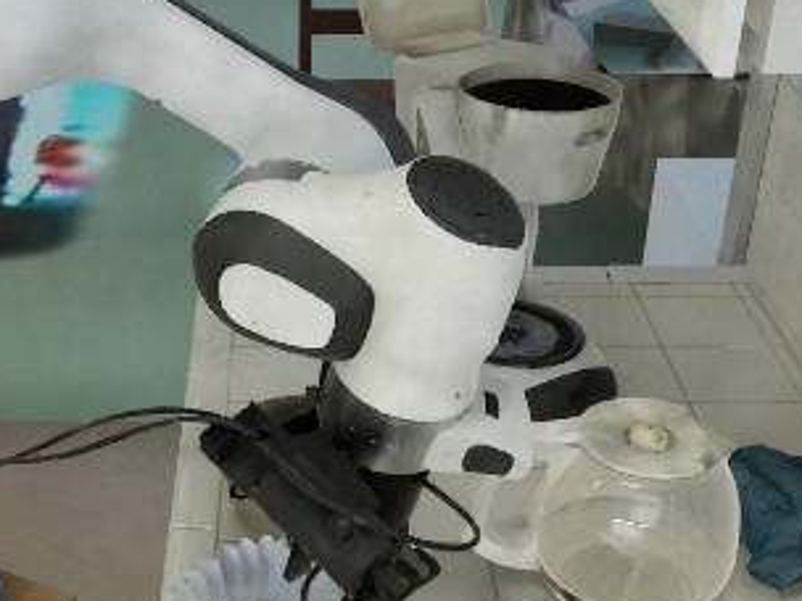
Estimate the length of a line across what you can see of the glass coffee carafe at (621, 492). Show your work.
Real size ≈ 17.3 cm
Edge pixels: (560, 597), (674, 403)
Apparent size = √((674 - 560)² + (597 - 403)²) = 225 px
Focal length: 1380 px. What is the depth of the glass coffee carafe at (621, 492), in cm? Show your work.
Depth = focal length · real size / apparent size = 1380 · 17.3 / 225 = 106.1 cm
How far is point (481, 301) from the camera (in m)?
0.730
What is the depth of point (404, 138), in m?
0.836
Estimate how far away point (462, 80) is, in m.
1.259
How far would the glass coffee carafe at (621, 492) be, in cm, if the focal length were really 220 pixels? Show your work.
Depth = focal length · real size / apparent size = 220 · 17.3 / 225 = 16.9 cm
